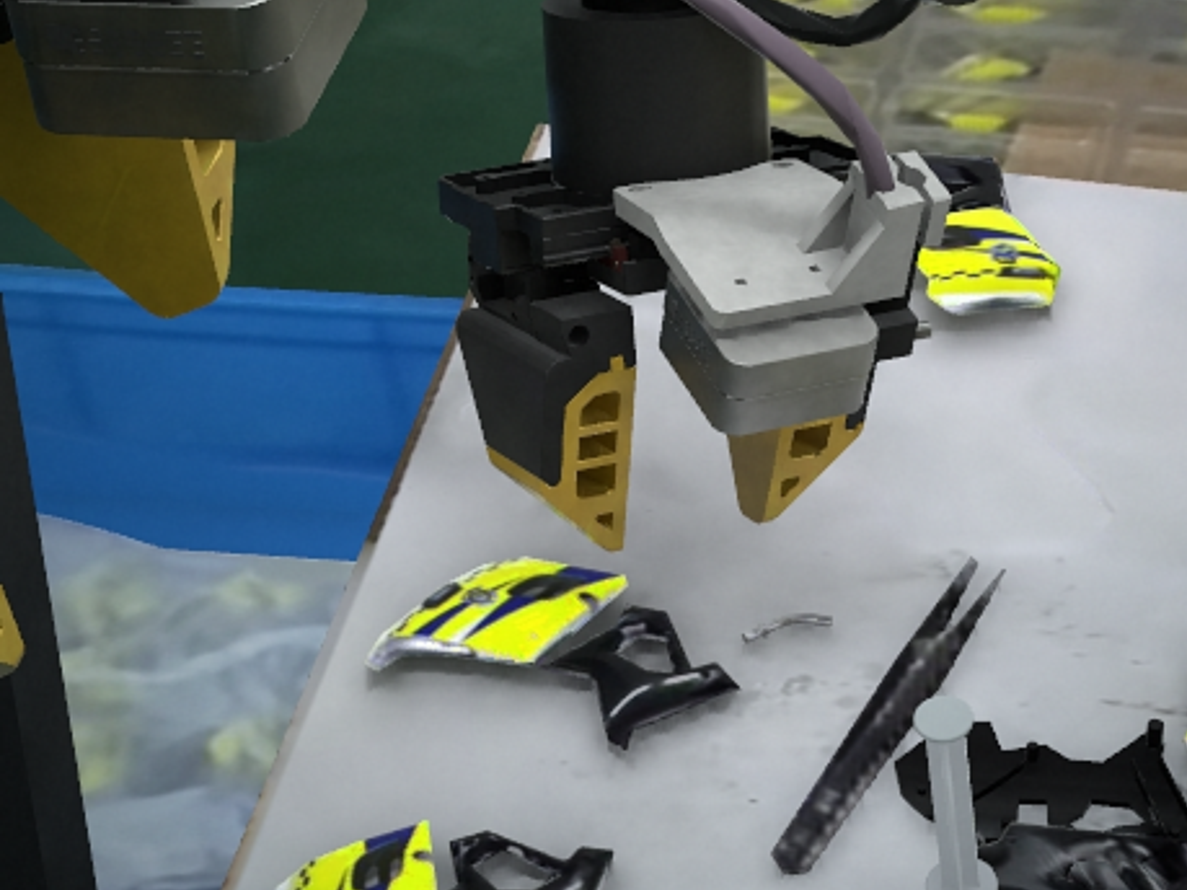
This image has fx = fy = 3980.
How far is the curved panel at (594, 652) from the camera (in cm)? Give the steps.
Real span ≈ 8.8 cm
Endpoints: (427, 598), (726, 695)
Span in the image = sqrt((726 - 427)^2 + (695 - 598)^2) = 314 px
Distance from the camera = focal length * real span / span in the image = 3980 * 8.8 / 314 = 111.5 cm
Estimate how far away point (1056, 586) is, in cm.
110.0
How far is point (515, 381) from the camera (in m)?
1.015
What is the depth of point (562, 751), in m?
1.053
